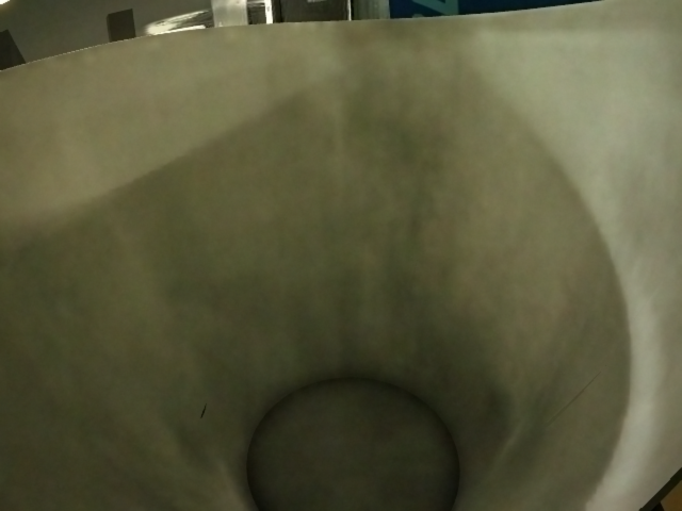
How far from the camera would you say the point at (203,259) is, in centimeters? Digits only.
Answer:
6.3
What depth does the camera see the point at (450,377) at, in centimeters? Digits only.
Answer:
7.6
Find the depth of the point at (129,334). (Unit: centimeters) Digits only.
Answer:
4.5
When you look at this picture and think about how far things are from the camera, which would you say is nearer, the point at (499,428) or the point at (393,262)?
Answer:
point at (499,428)
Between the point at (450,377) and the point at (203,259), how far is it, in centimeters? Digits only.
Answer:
6.8
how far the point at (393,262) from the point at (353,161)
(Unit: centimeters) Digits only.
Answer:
2.7
